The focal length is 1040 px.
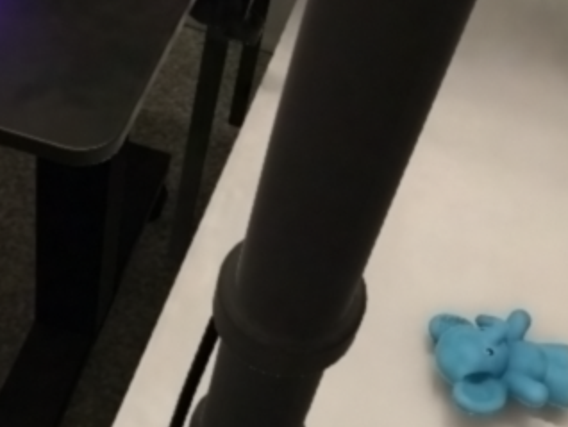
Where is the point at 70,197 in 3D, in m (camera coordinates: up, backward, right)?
(0.016, -1.029, -0.202)

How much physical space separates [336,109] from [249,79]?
0.87 metres

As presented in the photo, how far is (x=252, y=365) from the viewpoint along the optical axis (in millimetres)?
216

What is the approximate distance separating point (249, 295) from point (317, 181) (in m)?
0.04

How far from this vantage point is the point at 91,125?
567 millimetres

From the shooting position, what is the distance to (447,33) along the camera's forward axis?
0.496 ft

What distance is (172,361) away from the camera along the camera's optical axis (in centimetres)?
61.0

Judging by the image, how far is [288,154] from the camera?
0.18m

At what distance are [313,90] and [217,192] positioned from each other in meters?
0.53

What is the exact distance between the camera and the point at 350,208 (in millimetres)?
180

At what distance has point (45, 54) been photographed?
0.59 m

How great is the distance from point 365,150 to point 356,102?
0.43 inches

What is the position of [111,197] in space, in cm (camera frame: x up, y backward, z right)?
(1.6, -104.2, -16.6)

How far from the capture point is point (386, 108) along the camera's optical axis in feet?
0.53
